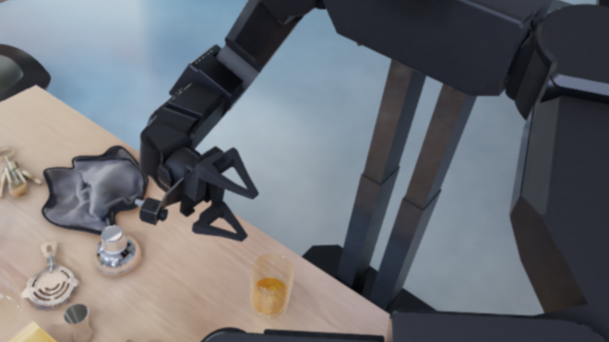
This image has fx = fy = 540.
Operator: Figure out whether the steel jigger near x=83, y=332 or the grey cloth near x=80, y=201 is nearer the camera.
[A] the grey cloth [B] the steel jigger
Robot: B
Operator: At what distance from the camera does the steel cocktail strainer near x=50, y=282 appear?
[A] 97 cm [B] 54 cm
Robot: A
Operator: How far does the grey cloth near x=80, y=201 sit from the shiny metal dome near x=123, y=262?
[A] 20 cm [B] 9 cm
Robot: A
